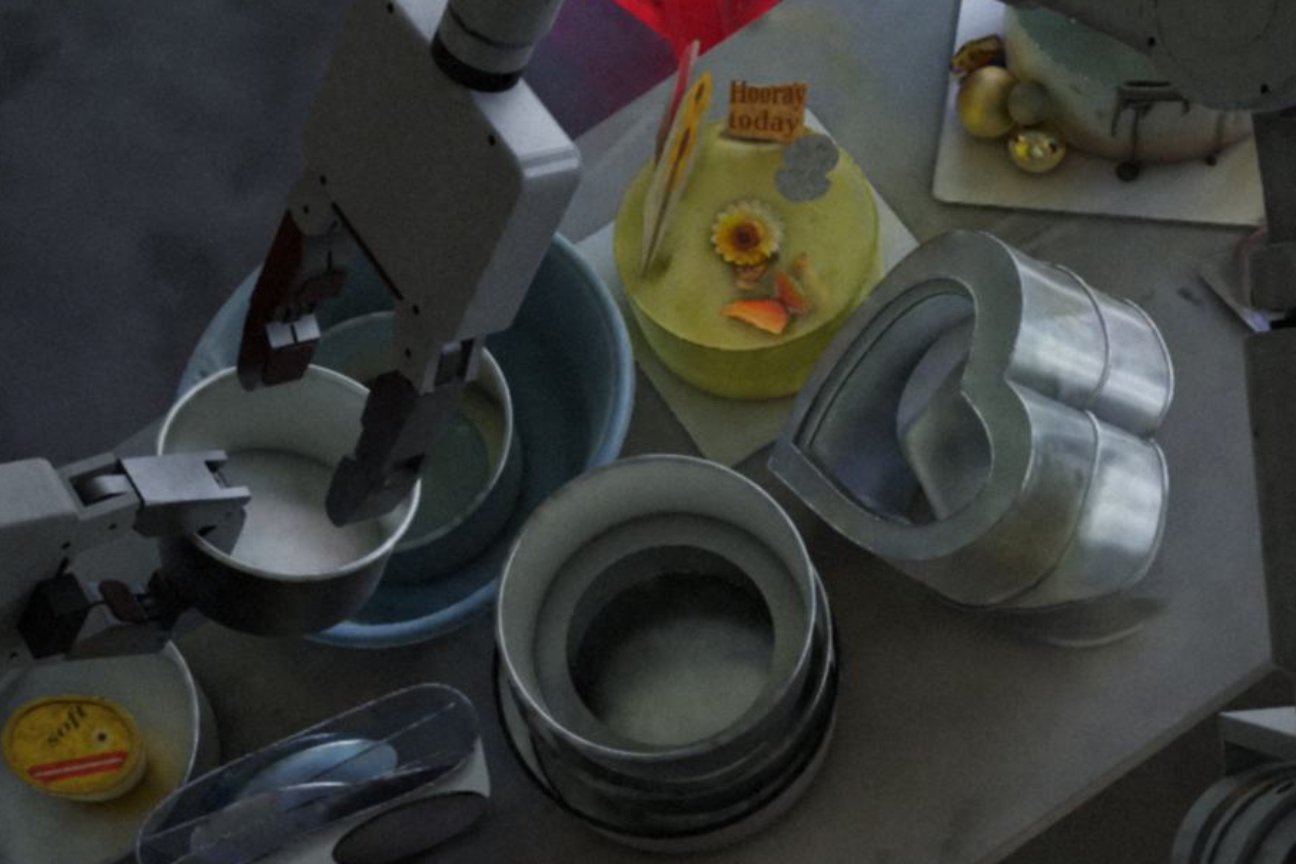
Input: What does the yellow oval tub measure lengthwise?
Output: 0.10m.
Input: How wide must the gripper open to fit around the silver heart shaped pan @ 1062,398?
Output: 0.24m.
Input: Test: the yellow oval tub width greater than 0.032m? Answer yes or no.
Output: Yes.
